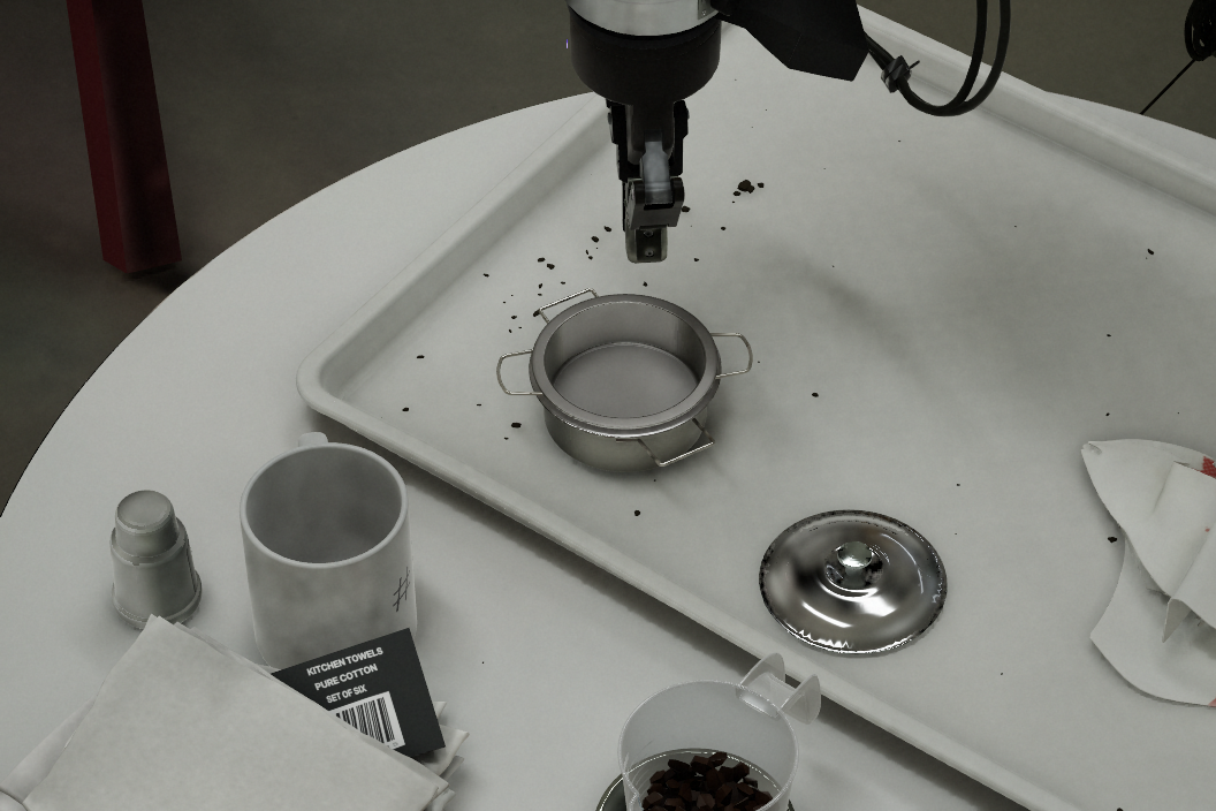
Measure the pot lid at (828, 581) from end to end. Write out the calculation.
Real size ≈ 9.7 cm
Opposite edges: (759, 581), (947, 581)
Size in the image = 947 - 759 = 188 px
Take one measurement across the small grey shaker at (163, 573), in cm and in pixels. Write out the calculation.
Real size ≈ 4.0 cm
Opposite edges: (114, 581), (194, 568)
Size in the image = sqrt((194 - 114)^2 + (581 - 568)^2) = 81 px
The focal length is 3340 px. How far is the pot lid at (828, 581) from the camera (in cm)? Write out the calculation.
Depth = focal length * real size / size in the image = 3340 * 9.7 / 188 = 172.3 cm
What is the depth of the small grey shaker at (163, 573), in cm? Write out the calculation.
Depth = focal length * real size / size in the image = 3340 * 4.0 / 81 = 164.9 cm
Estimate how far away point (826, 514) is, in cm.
173.9
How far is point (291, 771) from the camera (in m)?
1.543
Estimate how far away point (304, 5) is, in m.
3.132
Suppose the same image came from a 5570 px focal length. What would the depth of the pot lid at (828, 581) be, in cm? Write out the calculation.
Depth = focal length * real size / size in the image = 5570 * 9.7 / 188 = 287.4 cm
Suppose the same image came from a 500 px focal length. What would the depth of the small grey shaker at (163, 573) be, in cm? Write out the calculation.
Depth = focal length * real size / size in the image = 500 * 4.0 / 81 = 24.7 cm
